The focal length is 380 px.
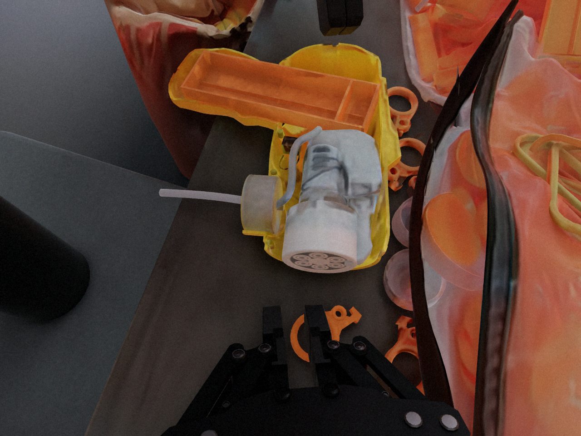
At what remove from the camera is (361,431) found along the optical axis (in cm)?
11.1

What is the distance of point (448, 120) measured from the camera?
0.20 metres

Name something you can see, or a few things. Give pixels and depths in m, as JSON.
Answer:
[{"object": "loop clips", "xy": [557, 220], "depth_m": 0.133}, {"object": "orange plastic ring", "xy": [343, 322], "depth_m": 0.191}]

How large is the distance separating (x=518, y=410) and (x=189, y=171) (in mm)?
862

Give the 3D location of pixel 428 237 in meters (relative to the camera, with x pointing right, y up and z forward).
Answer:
(0.064, -0.009, 0.178)

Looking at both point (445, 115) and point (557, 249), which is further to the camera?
point (445, 115)

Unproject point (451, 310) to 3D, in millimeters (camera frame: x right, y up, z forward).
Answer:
(75, -43, 178)

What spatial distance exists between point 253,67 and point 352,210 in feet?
0.37

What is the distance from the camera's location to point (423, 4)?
0.821 feet

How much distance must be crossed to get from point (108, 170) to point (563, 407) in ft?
2.47

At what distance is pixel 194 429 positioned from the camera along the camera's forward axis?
11.3cm

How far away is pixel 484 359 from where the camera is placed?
12.2 centimetres

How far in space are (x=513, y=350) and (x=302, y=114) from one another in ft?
0.47

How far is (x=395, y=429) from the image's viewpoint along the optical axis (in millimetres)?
112

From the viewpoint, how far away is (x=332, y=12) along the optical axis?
170 millimetres

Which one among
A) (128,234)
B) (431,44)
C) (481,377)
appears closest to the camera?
(481,377)

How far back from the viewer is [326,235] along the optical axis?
0.541 feet

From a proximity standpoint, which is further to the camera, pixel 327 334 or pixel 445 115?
pixel 445 115
